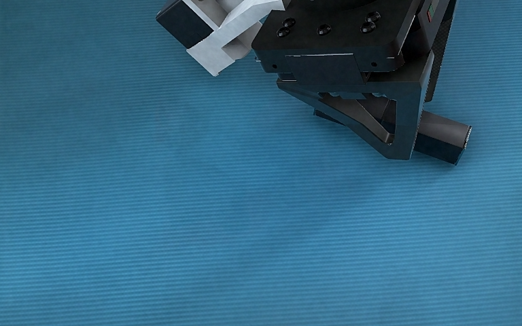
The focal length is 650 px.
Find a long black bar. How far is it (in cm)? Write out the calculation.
Pixel: (444, 142)
Endpoints: (434, 157), (447, 118)
Span in pixels = sqrt((447 - 434)^2 + (157 - 118)^2) = 41 px
Physical span ≈ 2.2 cm
Distance from the camera = focal length * physical span / span in pixels = 650 * 2.2 / 41 = 34.9 cm
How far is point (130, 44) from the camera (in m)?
0.389
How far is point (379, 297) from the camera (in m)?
0.308
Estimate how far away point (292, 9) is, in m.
0.282
